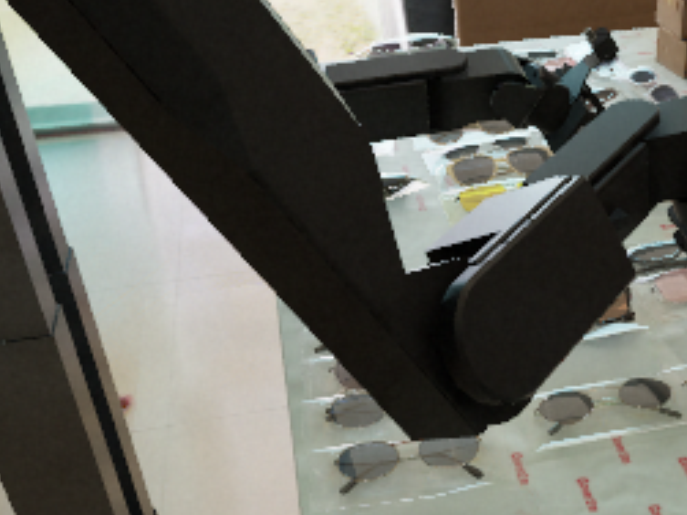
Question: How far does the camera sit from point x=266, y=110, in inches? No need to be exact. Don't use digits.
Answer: twenty inches

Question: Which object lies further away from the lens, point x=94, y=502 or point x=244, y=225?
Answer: point x=94, y=502

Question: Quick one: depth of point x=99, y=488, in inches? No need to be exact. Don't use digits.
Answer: thirty-five inches

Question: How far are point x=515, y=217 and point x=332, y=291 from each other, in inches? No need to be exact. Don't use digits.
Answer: five inches

